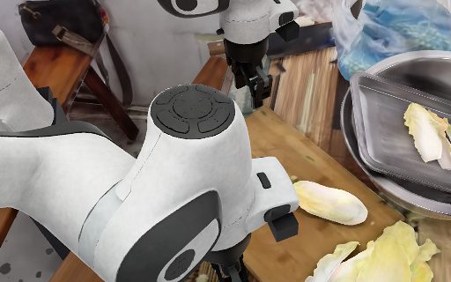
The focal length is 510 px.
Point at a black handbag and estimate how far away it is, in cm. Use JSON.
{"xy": [48, 32], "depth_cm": 160.6}
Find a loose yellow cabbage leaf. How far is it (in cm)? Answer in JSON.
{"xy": [411, 247], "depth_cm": 82.4}
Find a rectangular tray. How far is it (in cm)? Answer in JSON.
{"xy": [391, 155], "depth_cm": 85.6}
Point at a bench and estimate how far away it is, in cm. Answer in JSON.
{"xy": [77, 59], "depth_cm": 159.2}
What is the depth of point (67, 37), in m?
1.62
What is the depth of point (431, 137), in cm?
87.9
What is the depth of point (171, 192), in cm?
39.3
